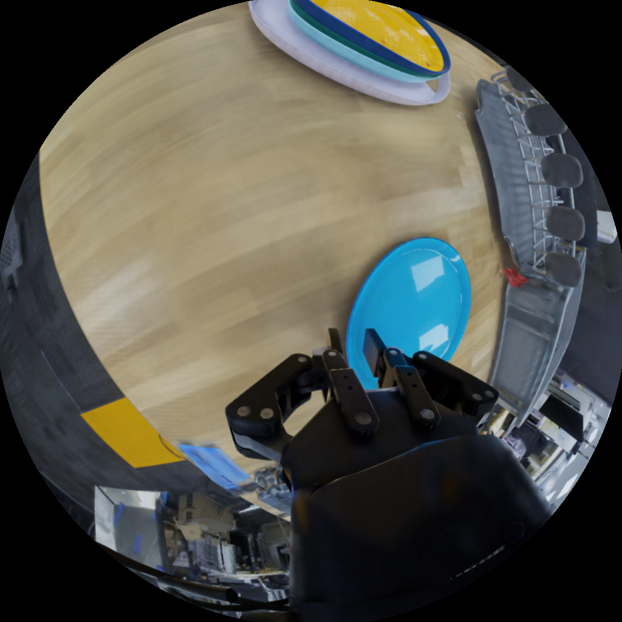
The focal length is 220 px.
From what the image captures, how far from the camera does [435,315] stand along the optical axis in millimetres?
216

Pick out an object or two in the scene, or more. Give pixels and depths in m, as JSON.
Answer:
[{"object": "dish rack", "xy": [533, 226], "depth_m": 0.162}, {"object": "light blue plate", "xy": [384, 75], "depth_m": 0.108}]

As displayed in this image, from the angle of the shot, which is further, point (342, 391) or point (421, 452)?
point (342, 391)

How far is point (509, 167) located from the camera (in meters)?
0.167

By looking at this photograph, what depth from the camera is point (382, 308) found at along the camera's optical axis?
19.2 cm

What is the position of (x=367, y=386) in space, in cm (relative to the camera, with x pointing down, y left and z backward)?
(7.7, -5.8, -20.9)

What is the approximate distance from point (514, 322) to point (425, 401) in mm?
332

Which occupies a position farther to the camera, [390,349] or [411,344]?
[411,344]

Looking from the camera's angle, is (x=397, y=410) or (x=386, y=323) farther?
(x=386, y=323)

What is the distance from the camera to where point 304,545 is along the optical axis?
29 mm

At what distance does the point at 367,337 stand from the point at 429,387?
60 millimetres

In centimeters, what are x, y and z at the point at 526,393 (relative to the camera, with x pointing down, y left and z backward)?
(15.3, -40.2, -24.1)

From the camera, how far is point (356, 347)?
0.644 feet

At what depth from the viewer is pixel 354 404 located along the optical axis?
0.078 meters

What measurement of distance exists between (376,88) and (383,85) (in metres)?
0.038

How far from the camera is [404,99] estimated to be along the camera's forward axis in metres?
0.115

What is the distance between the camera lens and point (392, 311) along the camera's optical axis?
7.70 inches

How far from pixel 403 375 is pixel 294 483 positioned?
68 millimetres
